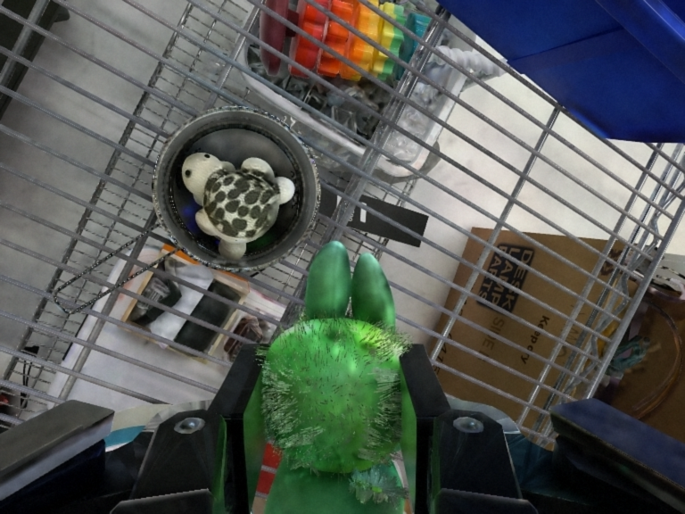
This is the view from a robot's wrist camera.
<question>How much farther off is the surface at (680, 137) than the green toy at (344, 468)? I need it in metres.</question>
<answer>0.191 m</answer>
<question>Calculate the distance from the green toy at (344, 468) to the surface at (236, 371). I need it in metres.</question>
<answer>0.034 m</answer>
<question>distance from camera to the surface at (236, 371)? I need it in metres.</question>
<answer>0.103 m</answer>
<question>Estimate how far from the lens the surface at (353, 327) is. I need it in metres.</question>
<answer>0.111 m</answer>
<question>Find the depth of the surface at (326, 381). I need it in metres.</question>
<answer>0.100 m</answer>
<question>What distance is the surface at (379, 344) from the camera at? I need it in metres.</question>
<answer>0.109 m</answer>
